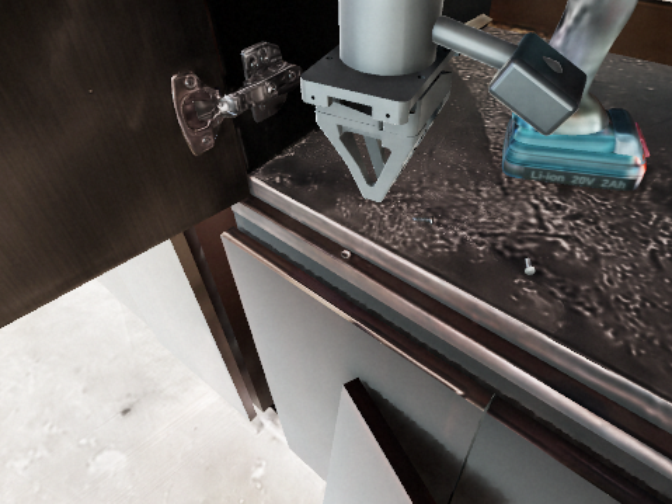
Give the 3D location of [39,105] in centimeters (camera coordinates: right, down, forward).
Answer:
(-17.4, -8.6, 27.0)

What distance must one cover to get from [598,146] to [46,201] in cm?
39.8

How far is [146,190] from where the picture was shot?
345 millimetres

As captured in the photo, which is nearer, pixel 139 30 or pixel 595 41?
pixel 139 30

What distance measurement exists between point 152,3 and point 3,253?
18.7 cm

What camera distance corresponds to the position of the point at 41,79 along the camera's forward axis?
0.264 metres

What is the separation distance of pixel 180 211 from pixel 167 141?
0.204ft

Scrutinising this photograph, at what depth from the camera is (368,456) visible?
395 millimetres

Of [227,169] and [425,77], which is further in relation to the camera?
[227,169]

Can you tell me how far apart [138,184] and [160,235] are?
5.1 cm

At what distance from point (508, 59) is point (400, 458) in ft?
0.964

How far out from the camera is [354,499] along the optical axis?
46.5cm

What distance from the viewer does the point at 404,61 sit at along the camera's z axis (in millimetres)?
244

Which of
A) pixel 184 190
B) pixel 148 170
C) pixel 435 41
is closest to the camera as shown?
pixel 435 41

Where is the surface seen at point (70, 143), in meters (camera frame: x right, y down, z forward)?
(-0.169, -0.069, 0.293)

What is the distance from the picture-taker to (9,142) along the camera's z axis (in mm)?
270

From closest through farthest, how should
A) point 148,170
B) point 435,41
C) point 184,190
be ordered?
point 435,41 → point 148,170 → point 184,190

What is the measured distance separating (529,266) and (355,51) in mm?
179

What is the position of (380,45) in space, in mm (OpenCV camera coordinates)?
(24, -109, 238)

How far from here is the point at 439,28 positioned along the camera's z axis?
24.0 cm

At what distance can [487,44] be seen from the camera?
0.234m

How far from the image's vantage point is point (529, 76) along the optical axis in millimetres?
220
